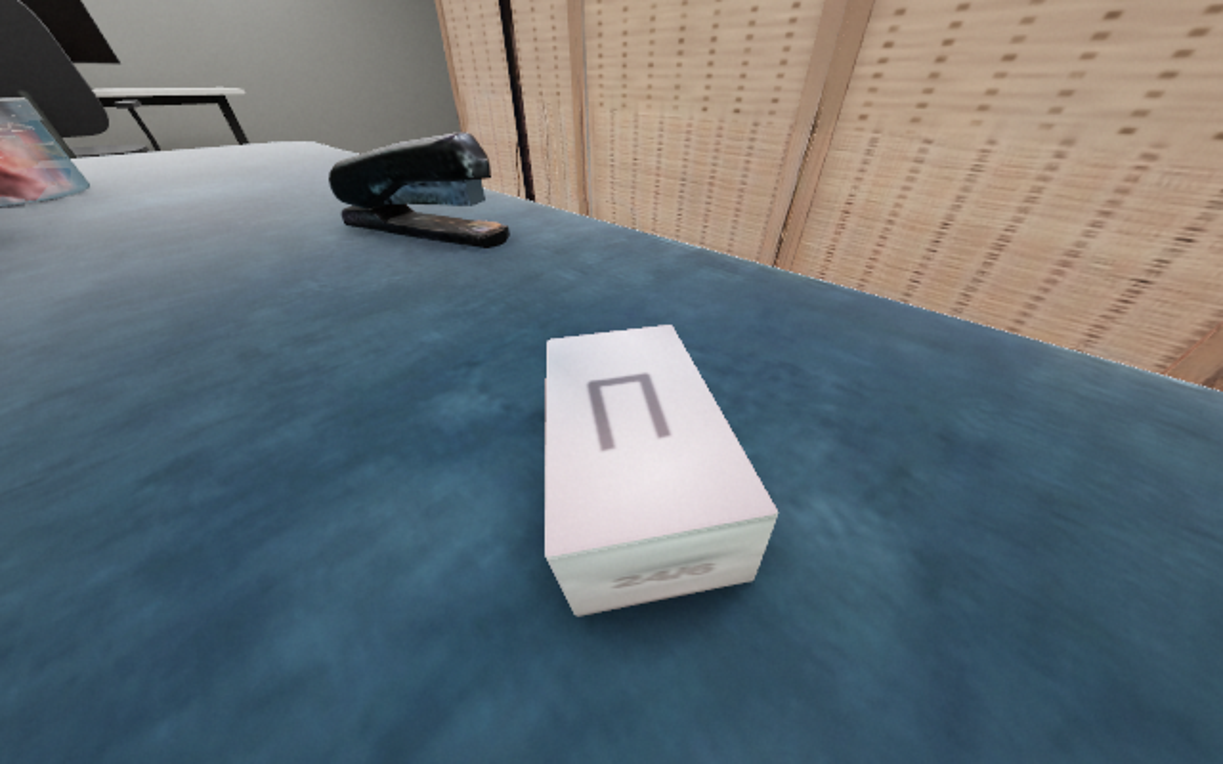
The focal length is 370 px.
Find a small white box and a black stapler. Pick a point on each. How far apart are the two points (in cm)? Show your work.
Small white box: pixel (644, 491), depth ≈ 6.0 cm
Black stapler: pixel (379, 197), depth ≈ 23.5 cm
Offset across the image ≈ 20.2 cm
Depth offset = 23.5 - 6.0 = 17.5 cm
Distance = √(offset across the image² + depth offset²) = √(20.2² + 17.5²) = 26.7 cm
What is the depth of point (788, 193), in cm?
59.8
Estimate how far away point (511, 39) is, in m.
0.613
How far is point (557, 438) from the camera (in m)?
0.069
